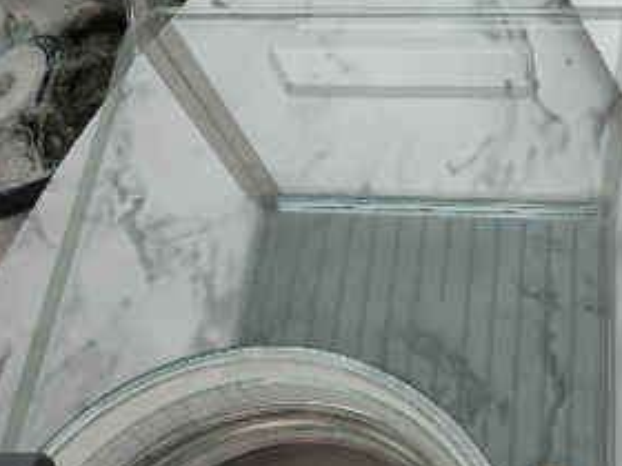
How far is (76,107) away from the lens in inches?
51.39

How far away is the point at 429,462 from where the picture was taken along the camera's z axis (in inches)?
7.67

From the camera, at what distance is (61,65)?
4.363 ft

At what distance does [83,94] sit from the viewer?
1.309 m
